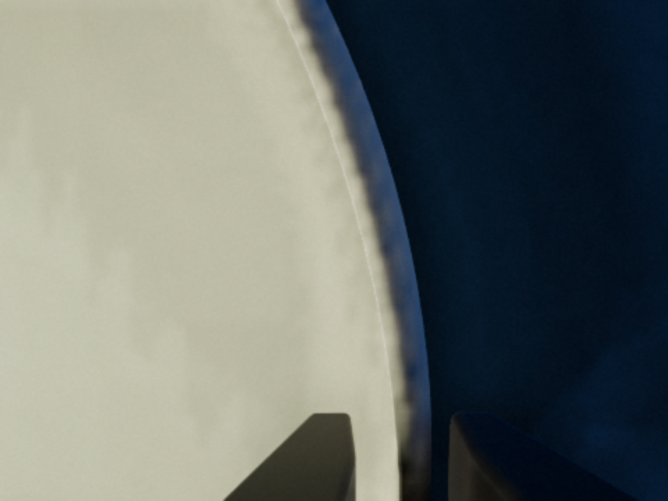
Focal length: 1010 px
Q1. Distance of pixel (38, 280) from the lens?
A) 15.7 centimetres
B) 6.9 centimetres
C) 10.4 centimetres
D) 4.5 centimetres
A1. A

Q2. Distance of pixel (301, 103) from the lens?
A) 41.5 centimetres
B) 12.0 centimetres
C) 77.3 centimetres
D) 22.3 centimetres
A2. B

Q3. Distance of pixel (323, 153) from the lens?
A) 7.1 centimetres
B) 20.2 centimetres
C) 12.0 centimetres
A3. C

